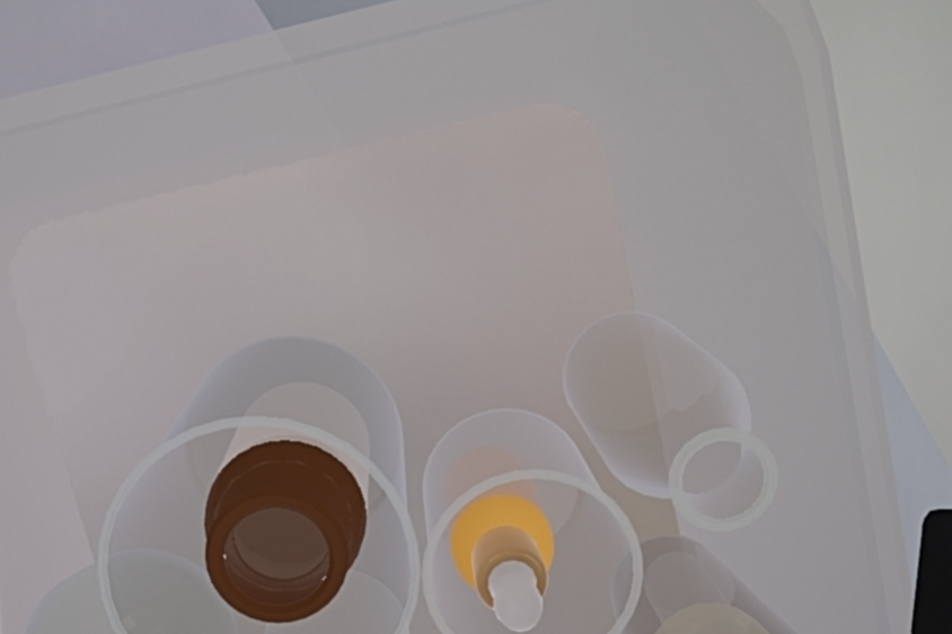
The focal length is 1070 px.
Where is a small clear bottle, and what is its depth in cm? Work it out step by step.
Pixel: (710, 470)
Edges: (624, 483), (719, 361)
Span in the image = sqrt((719 - 624)^2 + (483 - 361)^2) = 155 px
Real span ≈ 3.9 cm
Distance from the camera = focal length * real span / span in the image = 1070 * 3.9 / 155 = 26.9 cm
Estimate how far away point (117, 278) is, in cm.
32.3
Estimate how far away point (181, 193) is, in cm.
31.8
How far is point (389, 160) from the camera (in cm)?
31.5
